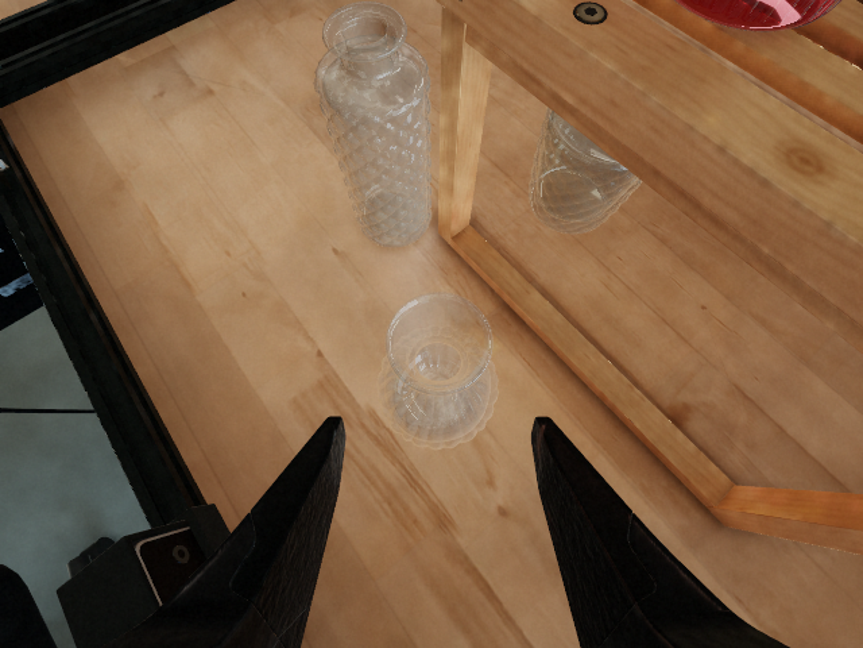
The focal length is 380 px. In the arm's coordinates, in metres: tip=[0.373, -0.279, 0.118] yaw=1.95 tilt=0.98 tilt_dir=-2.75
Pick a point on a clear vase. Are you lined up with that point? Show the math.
Clear vase: at (453, 338)
Where the gripper would land if lowered vertically: (436, 441)
Error right in the picture ~ 0.006 m
Error up in the picture ~ 0.037 m
Picture right, in the arm's axes = (cos(yaw), sin(yaw)) = (cos(1.95), sin(1.95)) = (-0.370, 0.929)
Picture up, in the arm's axes = (-sin(yaw), cos(yaw)) = (-0.929, -0.370)
Move = error right * picture right + error up * picture up = 0.006 * (-0.370, 0.929) + 0.037 * (-0.929, -0.370) = (-0.037, -0.008) m
Goal = tip + move = (0.373, -0.279) + (-0.037, -0.008) = (0.336, -0.287) m
Length of the move = sqrt((-0.037)**2 + (-0.008)**2) = 0.038 m
Lined up (within 0.02 m)? 0.038 >= 0.02, so no
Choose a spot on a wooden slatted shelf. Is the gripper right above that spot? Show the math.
Wooden slatted shelf: at (700, 149)
Where the gripper would land if lowered vertically: (436, 441)
Error right in the picture ~ 0.067 m
Error up in the picture ~ 0.066 m
Picture right, in the arm's axes = (cos(yaw), sin(yaw)) = (cos(1.95), sin(1.95)) = (-0.370, 0.929)
Picture up, in the arm's axes = (-sin(yaw), cos(yaw)) = (-0.929, -0.370)
Move = error right * picture right + error up * picture up = 0.067 * (-0.370, 0.929) + 0.066 * (-0.929, -0.370) = (-0.086, 0.038) m
Goal = tip + move = (0.373, -0.279) + (-0.086, 0.038) = (0.287, -0.241) m
Length of the move = sqrt((-0.086)**2 + 0.038**2) = 0.094 m
Lined up (within 0.02 m)? 0.094 >= 0.02, so no
